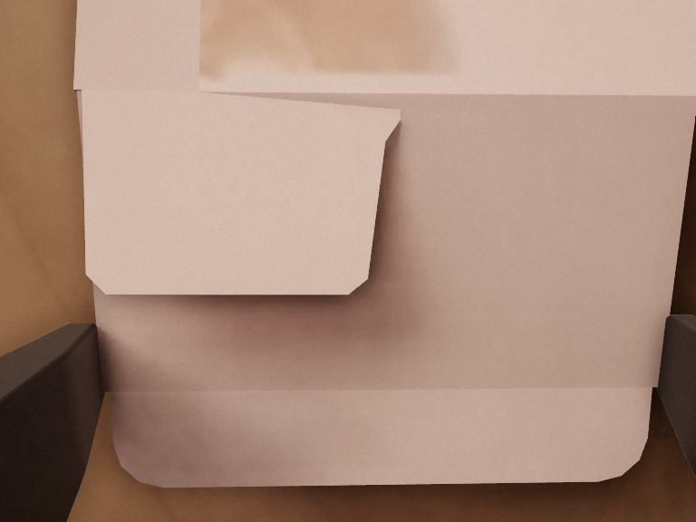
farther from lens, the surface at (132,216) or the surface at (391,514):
The surface at (391,514).
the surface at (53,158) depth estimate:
5.0 inches.
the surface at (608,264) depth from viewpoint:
4.2 inches.
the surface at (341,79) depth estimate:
3.9 inches.
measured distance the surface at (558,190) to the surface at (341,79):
1.3 inches.
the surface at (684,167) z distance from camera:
4.1 inches.
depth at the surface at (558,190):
4.1 inches.
